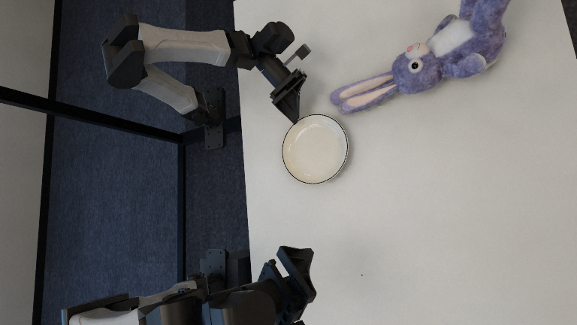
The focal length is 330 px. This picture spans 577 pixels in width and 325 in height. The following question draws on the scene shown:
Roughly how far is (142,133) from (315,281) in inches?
52.24

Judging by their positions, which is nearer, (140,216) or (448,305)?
(448,305)

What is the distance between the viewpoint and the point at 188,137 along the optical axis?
199.1 cm

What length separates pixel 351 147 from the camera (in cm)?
83.8

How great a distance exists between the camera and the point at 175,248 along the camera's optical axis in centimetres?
206.1

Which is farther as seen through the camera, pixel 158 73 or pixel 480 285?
pixel 158 73

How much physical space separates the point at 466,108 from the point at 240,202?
1383mm

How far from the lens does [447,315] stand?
0.70 metres

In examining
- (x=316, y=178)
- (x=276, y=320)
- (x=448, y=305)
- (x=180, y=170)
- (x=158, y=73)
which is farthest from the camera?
(x=180, y=170)

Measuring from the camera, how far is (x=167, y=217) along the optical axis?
2.12 metres

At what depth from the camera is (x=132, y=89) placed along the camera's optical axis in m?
2.43

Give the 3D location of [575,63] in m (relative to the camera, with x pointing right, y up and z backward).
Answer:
(0.571, 0.196, -0.655)

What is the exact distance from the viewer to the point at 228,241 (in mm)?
1893

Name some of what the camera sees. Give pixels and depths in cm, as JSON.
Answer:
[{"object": "white plate", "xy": [313, 138], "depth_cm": 87.6}, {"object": "purple rabbit doll", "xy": [474, 37], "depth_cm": 64.4}]

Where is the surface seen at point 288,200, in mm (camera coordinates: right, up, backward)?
(1, -104, -899)

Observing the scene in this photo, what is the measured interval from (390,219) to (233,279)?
1.563ft

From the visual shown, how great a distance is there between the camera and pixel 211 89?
1052 millimetres

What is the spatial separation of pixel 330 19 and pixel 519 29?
443mm
